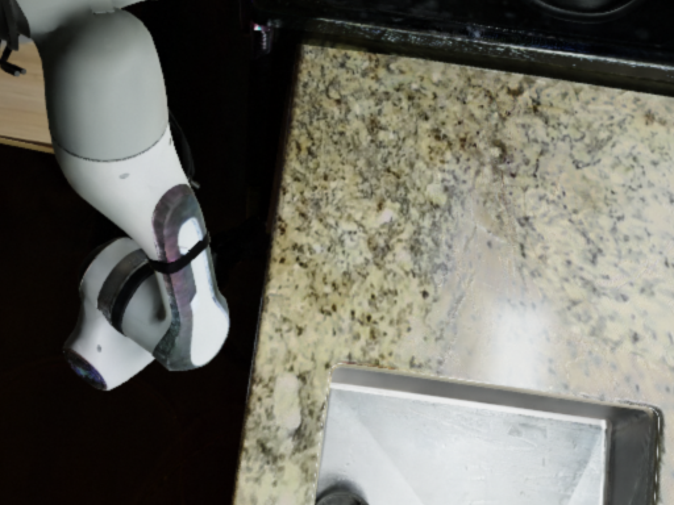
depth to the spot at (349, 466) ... 47.6 in
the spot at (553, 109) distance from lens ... 47.0 in
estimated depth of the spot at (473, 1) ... 45.6 in
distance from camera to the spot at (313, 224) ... 44.3 in
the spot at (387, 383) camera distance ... 47.2 in
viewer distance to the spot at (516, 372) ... 43.7 in
